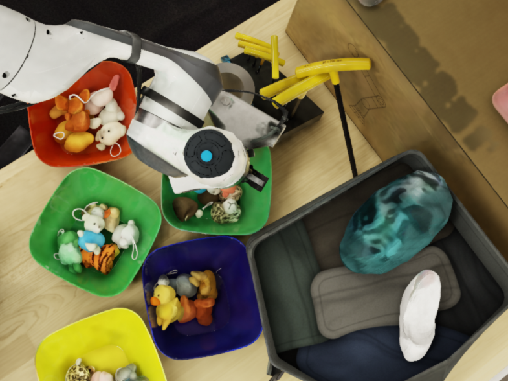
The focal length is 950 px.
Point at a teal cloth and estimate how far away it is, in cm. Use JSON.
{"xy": [421, 205], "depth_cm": 142.9}
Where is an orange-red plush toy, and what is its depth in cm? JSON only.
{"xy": [203, 315], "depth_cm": 166.4}
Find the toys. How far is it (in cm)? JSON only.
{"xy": [109, 113], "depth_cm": 177.3}
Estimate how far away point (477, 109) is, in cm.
152.1
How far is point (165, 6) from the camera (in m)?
2.875
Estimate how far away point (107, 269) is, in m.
1.675
